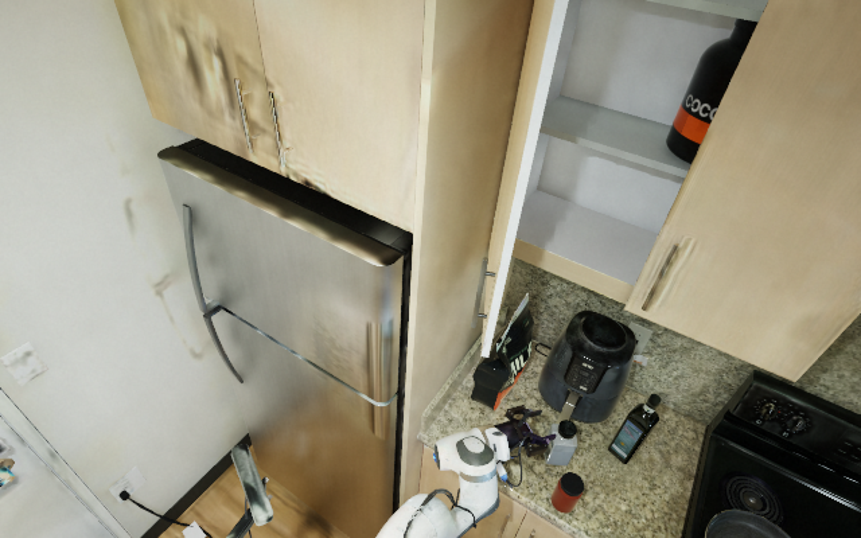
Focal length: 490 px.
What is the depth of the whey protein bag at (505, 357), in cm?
170.8
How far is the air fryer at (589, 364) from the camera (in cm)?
159.7
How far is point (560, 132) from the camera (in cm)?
118.5
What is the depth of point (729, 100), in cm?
89.9
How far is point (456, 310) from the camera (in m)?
1.423
